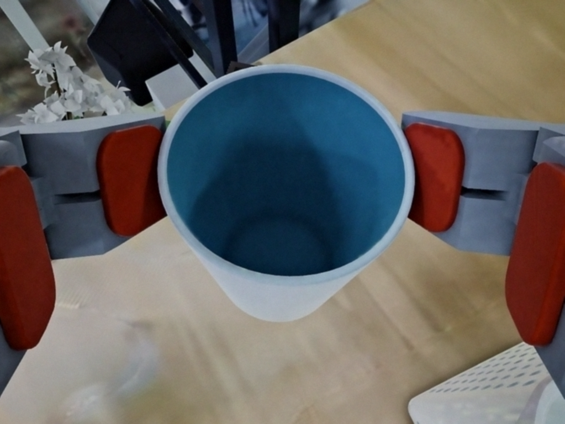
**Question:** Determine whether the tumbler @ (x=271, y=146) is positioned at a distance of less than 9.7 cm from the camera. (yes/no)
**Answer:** no

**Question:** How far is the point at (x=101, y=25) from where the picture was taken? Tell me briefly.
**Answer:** Looks like 125.5 cm.

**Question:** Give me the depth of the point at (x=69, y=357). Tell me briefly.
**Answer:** 35.7 cm from the camera.

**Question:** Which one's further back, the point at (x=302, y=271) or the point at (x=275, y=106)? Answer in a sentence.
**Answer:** The farther one is the point at (x=302, y=271).

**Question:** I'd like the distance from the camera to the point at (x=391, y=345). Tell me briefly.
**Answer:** Somewhere near 36.5 cm.

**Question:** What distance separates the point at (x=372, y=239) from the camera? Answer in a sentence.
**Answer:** I'd say 13.7 cm.

